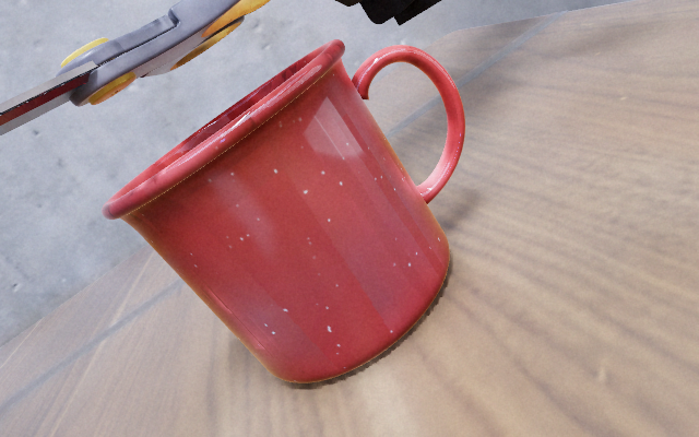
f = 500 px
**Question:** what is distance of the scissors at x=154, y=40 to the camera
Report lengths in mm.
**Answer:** about 142 millimetres

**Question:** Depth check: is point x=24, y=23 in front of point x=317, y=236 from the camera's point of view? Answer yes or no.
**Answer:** no

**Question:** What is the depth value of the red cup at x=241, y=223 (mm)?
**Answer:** about 128 millimetres

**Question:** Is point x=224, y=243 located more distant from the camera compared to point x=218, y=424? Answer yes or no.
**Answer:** no

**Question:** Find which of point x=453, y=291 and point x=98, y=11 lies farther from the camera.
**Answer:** point x=98, y=11

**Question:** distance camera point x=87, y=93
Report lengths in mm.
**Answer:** about 130 millimetres

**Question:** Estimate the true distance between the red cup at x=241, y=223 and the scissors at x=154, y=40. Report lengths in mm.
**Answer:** about 61 millimetres

